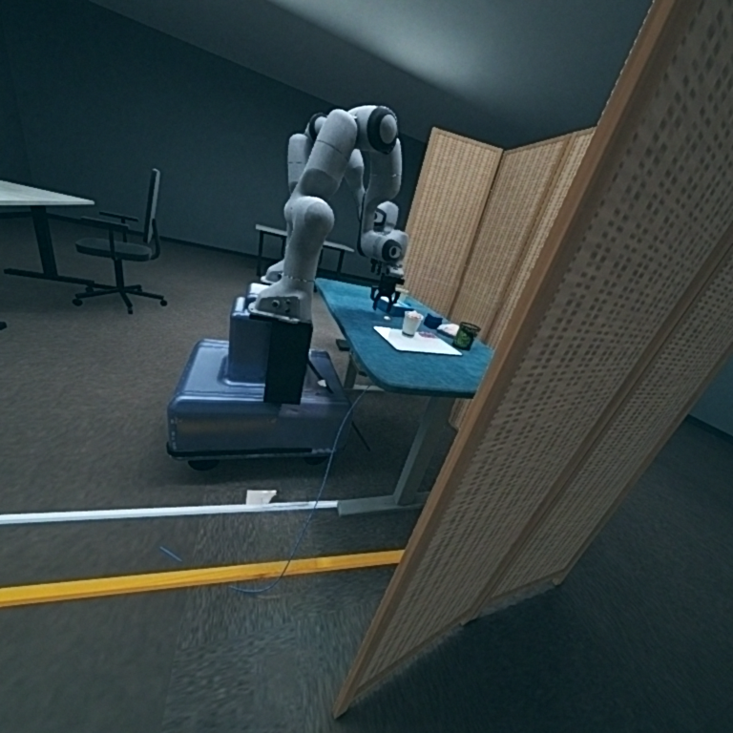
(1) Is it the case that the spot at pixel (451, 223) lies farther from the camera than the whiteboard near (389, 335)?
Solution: Yes.
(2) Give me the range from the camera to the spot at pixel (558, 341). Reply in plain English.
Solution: Approximately 388mm.
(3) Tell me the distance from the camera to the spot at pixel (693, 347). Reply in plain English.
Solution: Its depth is about 666mm.
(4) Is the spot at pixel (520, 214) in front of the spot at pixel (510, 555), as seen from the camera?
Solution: No.
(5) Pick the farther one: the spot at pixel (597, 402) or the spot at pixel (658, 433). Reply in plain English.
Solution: That would be the spot at pixel (658, 433).
